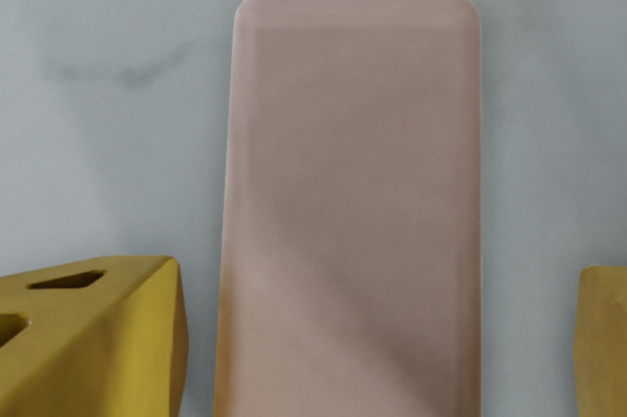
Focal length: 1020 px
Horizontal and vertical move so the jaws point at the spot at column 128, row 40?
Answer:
You'd go 0.038m left and 0.006m up.
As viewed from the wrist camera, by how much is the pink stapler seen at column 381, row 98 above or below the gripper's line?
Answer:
Just 0.020m up.
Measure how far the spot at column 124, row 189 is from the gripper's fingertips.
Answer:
About 0.052m.
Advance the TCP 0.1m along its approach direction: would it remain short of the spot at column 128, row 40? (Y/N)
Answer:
N
